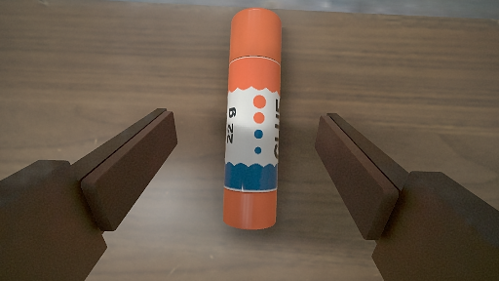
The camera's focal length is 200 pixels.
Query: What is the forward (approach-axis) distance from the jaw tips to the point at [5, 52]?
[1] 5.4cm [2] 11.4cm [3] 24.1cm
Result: [1]
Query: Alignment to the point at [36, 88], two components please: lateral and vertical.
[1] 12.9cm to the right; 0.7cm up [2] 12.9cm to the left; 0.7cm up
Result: [2]
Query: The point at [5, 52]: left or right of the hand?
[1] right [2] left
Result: [2]
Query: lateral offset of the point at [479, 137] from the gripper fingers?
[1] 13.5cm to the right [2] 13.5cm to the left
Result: [1]
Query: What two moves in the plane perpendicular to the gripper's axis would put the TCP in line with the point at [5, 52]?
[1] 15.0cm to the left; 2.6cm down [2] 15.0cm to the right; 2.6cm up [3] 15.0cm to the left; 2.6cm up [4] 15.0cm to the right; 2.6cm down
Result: [3]
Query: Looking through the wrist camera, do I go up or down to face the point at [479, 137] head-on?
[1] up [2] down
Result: [2]
